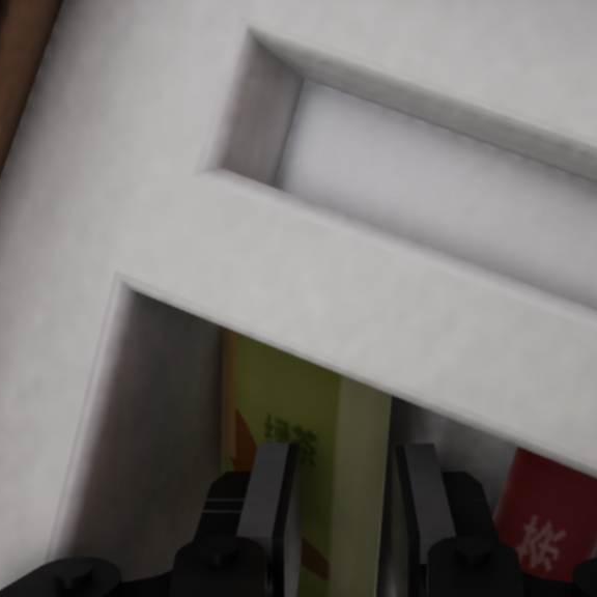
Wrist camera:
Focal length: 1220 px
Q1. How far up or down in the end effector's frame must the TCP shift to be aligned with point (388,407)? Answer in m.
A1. up by 0.016

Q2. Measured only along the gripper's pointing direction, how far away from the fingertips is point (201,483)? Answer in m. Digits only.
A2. 0.020

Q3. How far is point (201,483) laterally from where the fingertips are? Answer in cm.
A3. left by 2.6

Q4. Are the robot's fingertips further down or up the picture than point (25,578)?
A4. up

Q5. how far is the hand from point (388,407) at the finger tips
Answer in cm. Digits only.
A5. 1.9

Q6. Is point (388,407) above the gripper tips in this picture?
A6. yes

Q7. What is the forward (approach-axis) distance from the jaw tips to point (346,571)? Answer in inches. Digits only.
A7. 0.7

